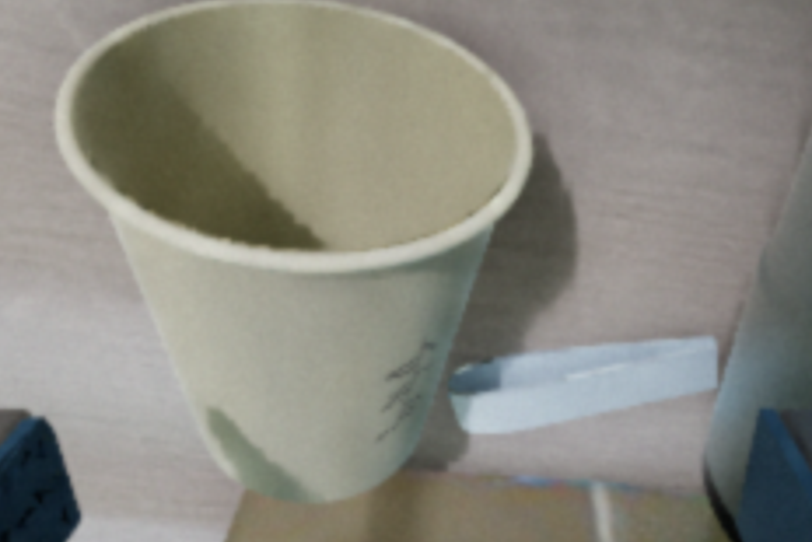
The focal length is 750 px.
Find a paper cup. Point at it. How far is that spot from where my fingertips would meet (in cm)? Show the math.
Where the fingertips would meet: at (408, 469), depth ~ 10.5 cm
Paper cup: at (365, 159), depth ~ 16.4 cm
Forward = object depth - fingertip depth = 16.4 - 10.5 = 5.9 cm
Right of the fingertips ~ -1.6 cm
Down from the fingertips ~ -6.0 cm
Total distance = sqrt(forward**2 + right**2 + down**2) = sqrt(5.9**2 + (-1.6)**2 + (-6.0)**2) = 8.6 cm
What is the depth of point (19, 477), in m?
0.095
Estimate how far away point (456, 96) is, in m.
0.144
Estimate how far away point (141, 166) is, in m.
0.136
